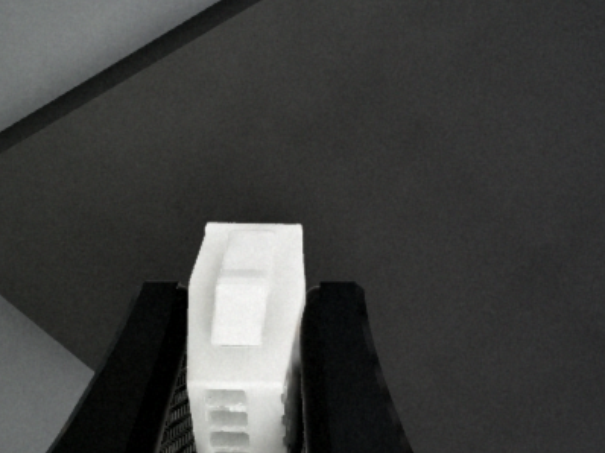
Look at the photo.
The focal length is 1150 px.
* **the surface at column 517, row 202 minus the white terminal block at column 253, row 329 depth:** 5.4 centimetres
* **the surface at column 143, row 233 minus the surface at column 166, row 297 depth:** 5.0 centimetres
* **the surface at column 76, row 333 minus the surface at column 395, row 47 depth:** 4.0 centimetres
* **estimated depth of the surface at column 69, row 312:** 19.0 centimetres
* **camera range to the surface at column 490, row 236:** 17.6 centimetres
